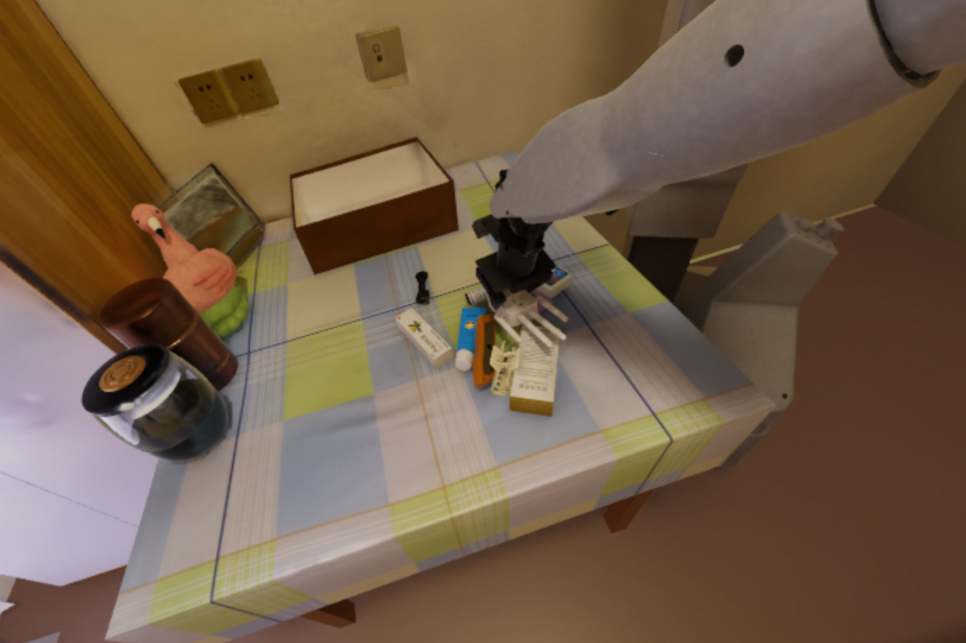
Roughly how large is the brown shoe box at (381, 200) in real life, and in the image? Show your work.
Physical span: about 35.4 cm
Edges: (293, 227), (451, 179)
Span in the image = sqrt((451 - 293)^2 + (227 - 179)^2) = 165 px
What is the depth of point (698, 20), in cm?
24.3
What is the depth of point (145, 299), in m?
0.570
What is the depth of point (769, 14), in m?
0.201
